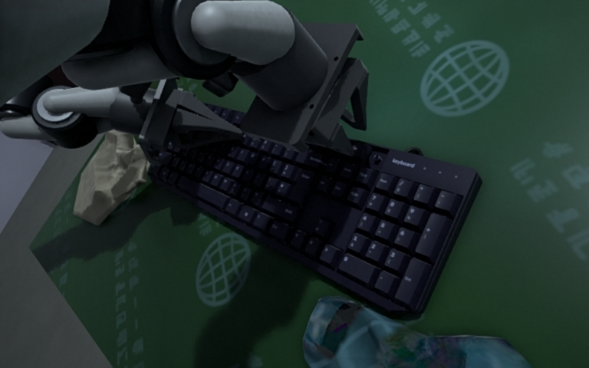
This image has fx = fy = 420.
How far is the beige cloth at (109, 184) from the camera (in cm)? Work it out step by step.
Physical size ≈ 14.7 cm
Endpoints: (88, 221), (135, 141)
Size in the image = √((135 − 88)² + (221 − 141)²) = 93 px
Distance from the camera = focal length × physical size / size in the image = 420 × 14.7 / 93 = 66.4 cm
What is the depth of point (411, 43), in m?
0.446
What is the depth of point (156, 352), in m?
0.472
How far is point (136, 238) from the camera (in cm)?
58.0
